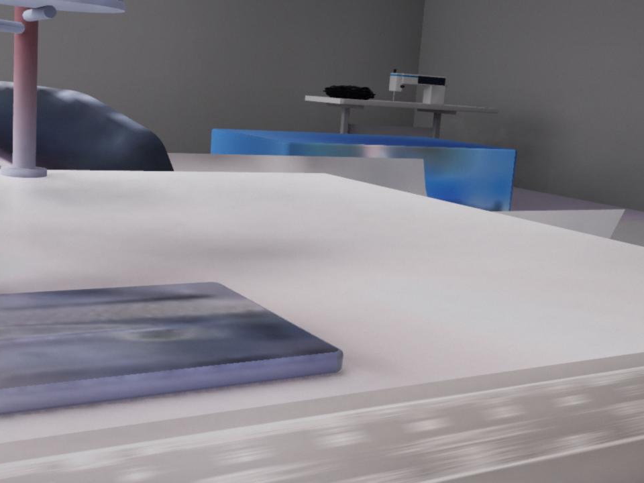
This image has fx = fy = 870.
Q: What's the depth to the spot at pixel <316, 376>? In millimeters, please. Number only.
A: 239
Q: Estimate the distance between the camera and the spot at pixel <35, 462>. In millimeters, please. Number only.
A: 177
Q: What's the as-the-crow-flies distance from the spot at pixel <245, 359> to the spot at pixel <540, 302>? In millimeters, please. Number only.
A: 161
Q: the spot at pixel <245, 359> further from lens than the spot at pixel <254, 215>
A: No.
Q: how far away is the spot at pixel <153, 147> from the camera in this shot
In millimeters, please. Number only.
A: 838
